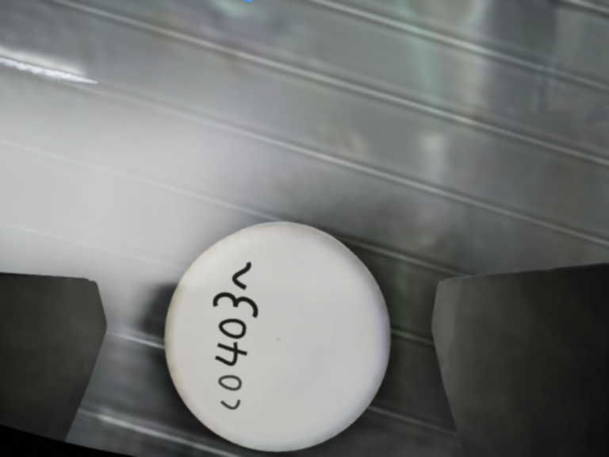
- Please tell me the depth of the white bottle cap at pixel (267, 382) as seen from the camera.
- 111 millimetres.
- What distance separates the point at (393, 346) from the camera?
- 136 millimetres.
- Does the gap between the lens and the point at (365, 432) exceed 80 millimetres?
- Yes.
